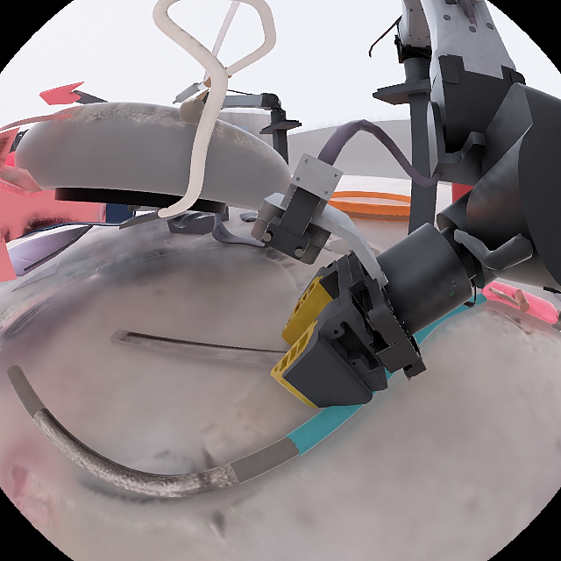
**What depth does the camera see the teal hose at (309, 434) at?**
11.8 cm.

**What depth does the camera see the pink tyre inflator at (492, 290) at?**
21.6 cm.

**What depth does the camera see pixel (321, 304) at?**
18.6 cm.

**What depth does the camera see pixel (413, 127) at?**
36.2 cm.

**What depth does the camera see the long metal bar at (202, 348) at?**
20.4 cm.

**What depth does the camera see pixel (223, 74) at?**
9.1 cm.

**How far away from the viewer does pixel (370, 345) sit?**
11.4 cm.

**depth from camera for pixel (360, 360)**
11.9 cm.

